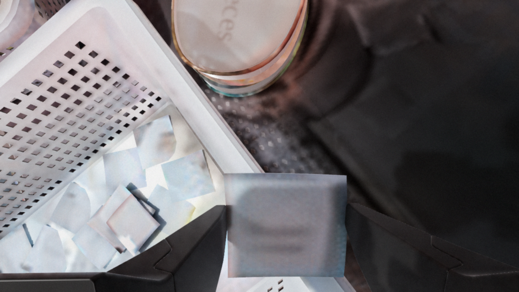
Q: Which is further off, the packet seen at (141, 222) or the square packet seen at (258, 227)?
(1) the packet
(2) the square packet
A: 1
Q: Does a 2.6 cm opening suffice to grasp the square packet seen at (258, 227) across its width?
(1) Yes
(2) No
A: 2
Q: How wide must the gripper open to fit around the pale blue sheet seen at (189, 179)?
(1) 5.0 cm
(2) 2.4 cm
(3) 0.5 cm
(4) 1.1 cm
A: 1
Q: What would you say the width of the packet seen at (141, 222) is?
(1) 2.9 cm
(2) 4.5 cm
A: 2
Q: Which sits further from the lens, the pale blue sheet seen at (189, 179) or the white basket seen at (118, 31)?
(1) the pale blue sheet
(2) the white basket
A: 1
